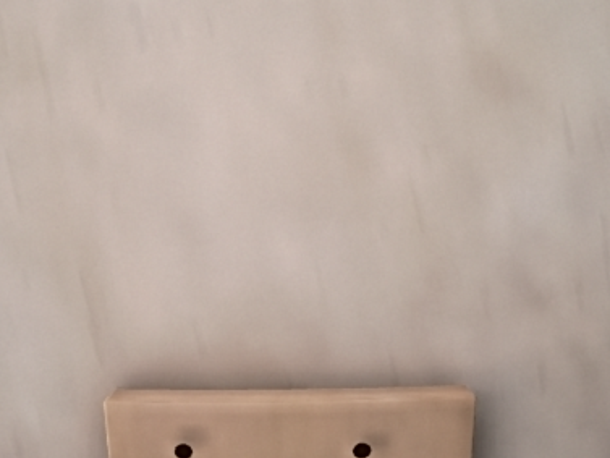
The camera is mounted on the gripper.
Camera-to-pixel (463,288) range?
approximately 0.115 m
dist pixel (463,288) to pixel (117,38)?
approximately 0.080 m
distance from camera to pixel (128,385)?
approximately 0.114 m
